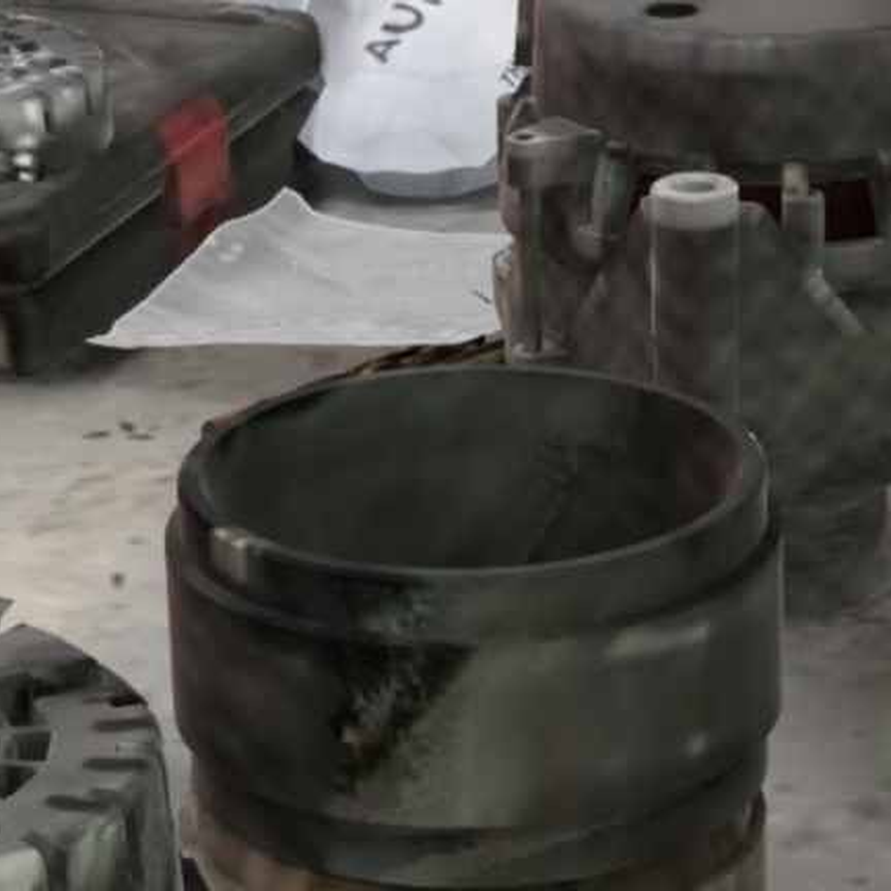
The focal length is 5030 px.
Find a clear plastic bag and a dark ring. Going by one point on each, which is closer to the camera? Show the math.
Clear plastic bag: pixel (283, 248), depth ≈ 146.9 cm
Dark ring: pixel (514, 590), depth ≈ 93.8 cm
Compare the depths: 93.8 < 146.9
Answer: dark ring
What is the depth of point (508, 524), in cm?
104.9
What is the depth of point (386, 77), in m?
1.527
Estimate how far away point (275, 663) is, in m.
0.955
